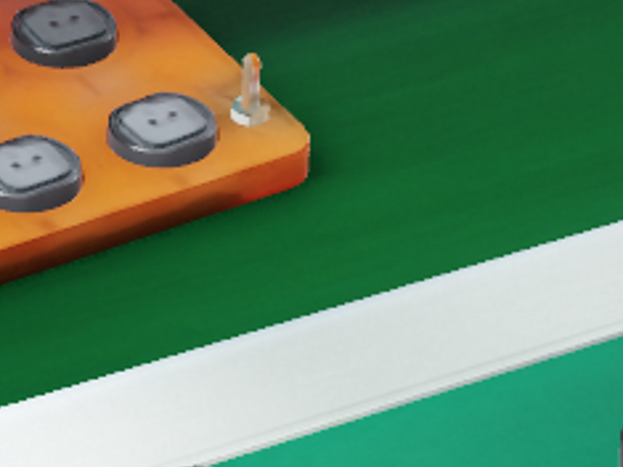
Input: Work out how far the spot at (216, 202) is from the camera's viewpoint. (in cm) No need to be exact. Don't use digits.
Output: One hundred thirteen centimetres.
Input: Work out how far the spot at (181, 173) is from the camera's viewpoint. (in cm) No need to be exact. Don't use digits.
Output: One hundred thirteen centimetres.
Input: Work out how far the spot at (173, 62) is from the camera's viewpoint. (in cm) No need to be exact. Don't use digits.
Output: One hundred seventeen centimetres.
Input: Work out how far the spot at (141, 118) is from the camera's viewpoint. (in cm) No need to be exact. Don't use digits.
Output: One hundred fourteen centimetres.
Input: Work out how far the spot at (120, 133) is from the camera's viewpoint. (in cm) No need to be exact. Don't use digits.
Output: One hundred thirteen centimetres.
